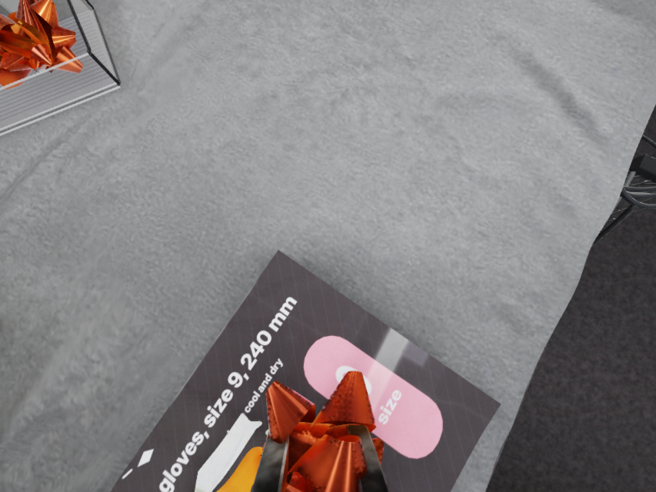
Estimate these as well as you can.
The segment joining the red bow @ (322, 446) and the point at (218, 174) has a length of 185mm.
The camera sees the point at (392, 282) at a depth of 189mm.
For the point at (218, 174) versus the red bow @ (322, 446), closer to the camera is the red bow @ (322, 446).
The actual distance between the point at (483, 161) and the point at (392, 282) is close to 113mm.
